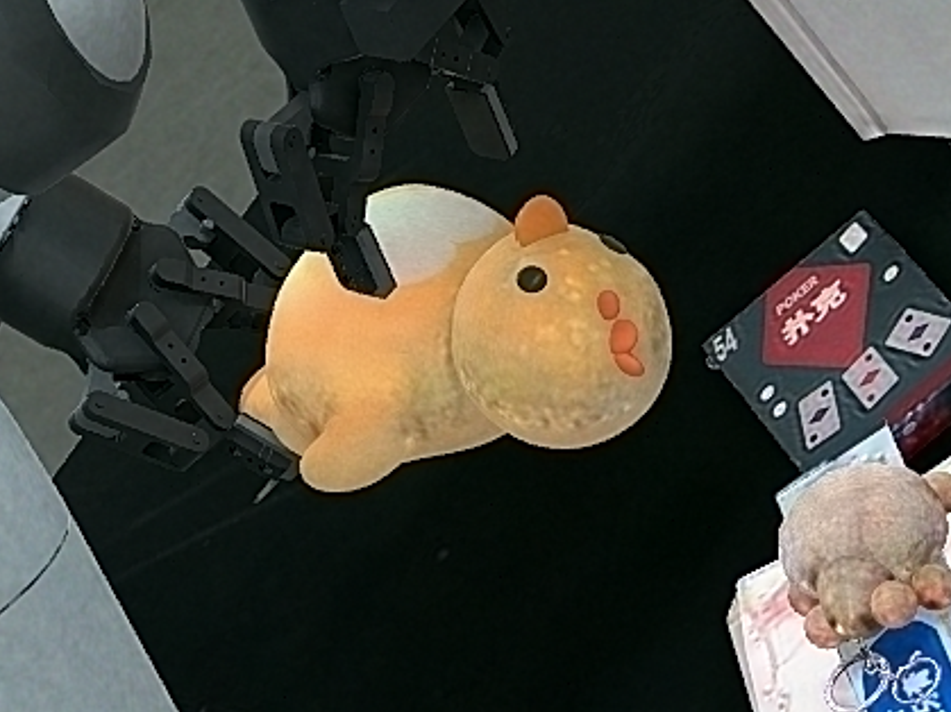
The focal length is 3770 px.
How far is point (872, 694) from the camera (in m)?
1.470
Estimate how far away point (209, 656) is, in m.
1.867
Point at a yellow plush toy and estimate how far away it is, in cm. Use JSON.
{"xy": [482, 368], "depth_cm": 160.1}
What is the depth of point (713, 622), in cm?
164.1
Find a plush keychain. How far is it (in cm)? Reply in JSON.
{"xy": [895, 534], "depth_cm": 146.9}
